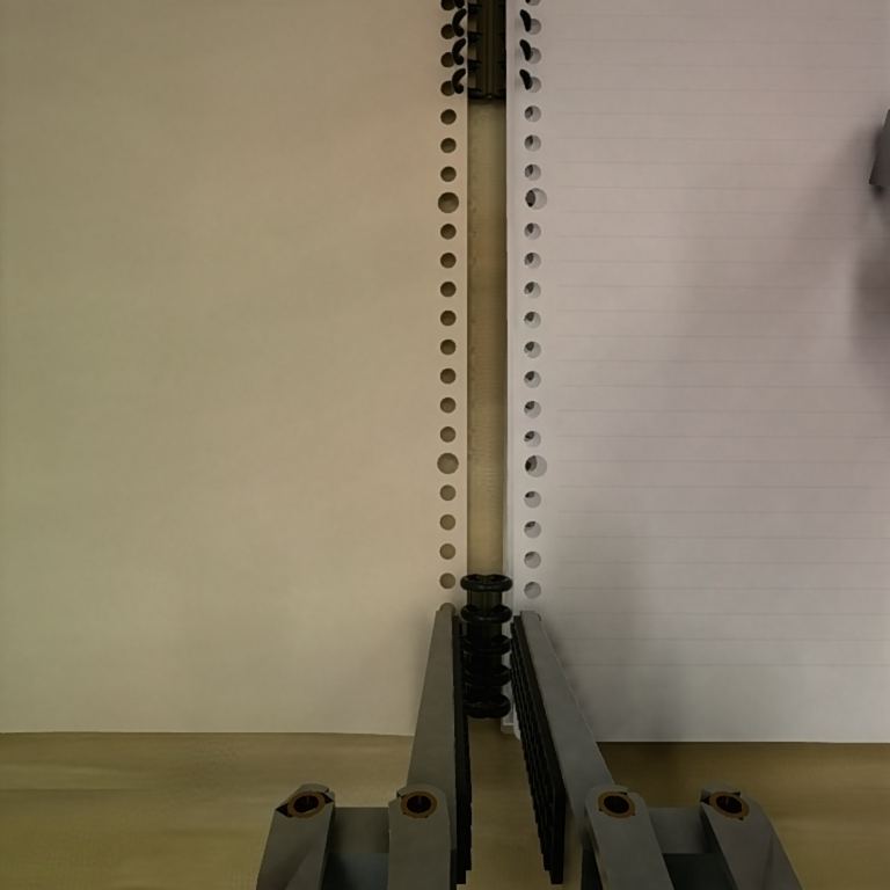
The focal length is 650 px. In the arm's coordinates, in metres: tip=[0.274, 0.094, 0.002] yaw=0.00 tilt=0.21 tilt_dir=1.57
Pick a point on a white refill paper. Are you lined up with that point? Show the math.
White refill paper: pixel (510, 199)
Where the gripper would land: (481, 630)
Error right in the picture ≈ 0.010 m
Error up in the picture ≈ 0.139 m
Picture right, in the arm's axes = (cos(yaw), sin(yaw)) = (cos(0.00), sin(0.00)) = (1.000, 0.000)
Picture up, in the arm's axes = (-sin(yaw), cos(yaw)) = (0.000, 1.000)
Move = error right × picture right + error up × picture up = 0.010 × (1.000, 0.000) + 0.139 × (0.000, 1.000) = (0.010, 0.139) m
New position = tip + move = (0.274, 0.094) + (0.010, 0.139) = (0.284, 0.233) m
Length of the move = √(0.010² + 0.139²) = 0.139 m
Lined up (within 0.02 m)? 0.139 ≥ 0.02, so no
